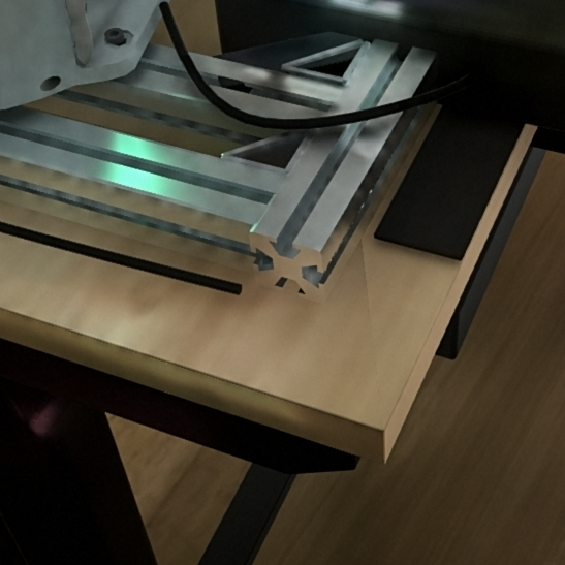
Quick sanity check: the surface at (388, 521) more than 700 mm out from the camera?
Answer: Yep.
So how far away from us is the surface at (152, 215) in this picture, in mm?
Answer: I'd say 608 mm.
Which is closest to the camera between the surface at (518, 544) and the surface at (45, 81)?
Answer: The surface at (45, 81) is closest.
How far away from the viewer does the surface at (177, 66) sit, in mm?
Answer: I'd estimate 667 mm.
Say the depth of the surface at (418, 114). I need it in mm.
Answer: Estimated at 659 mm.
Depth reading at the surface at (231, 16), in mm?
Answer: Depth: 703 mm.
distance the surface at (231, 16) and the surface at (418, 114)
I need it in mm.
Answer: Roughly 134 mm in a straight line.
